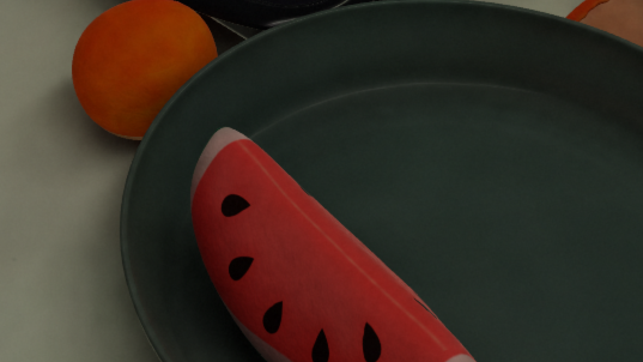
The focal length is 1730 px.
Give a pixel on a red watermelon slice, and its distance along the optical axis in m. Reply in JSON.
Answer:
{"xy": [332, 335], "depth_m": 0.547}

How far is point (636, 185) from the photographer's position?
0.67 m

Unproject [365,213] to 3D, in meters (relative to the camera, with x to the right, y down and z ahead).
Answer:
(0.017, 0.012, 0.647)

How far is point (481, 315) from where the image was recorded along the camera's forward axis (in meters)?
0.62

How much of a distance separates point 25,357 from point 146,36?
0.13 metres

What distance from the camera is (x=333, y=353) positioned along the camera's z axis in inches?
21.50

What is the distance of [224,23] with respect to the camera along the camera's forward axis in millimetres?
717

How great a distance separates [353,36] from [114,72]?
0.10m

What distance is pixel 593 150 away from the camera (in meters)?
0.68

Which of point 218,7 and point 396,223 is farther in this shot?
point 218,7

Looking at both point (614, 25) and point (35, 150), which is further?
point (614, 25)

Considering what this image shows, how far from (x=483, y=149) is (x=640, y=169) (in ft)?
0.20

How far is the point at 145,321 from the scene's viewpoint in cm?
56.0

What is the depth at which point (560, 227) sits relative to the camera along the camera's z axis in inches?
25.64

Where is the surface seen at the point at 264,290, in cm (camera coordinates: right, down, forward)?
(-1.9, 3.6, 56.6)

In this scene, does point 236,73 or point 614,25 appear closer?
point 236,73

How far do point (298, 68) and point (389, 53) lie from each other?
0.04 m

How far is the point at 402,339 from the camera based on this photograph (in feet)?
1.74
